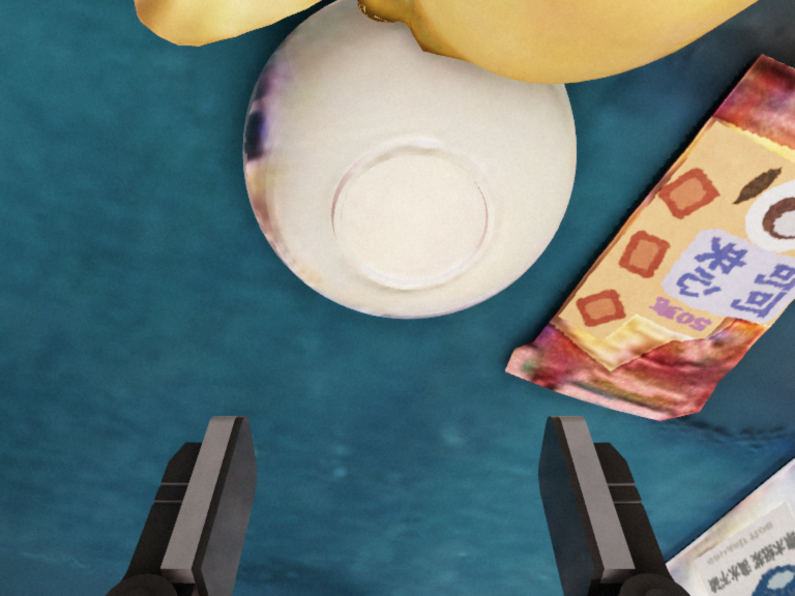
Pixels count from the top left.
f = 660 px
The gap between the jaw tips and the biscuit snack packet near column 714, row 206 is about 17 cm.
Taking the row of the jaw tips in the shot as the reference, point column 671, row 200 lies above it.
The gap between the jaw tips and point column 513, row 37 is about 10 cm.
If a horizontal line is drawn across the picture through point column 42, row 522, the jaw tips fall above it.
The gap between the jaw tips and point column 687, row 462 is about 27 cm.
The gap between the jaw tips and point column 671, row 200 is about 16 cm.
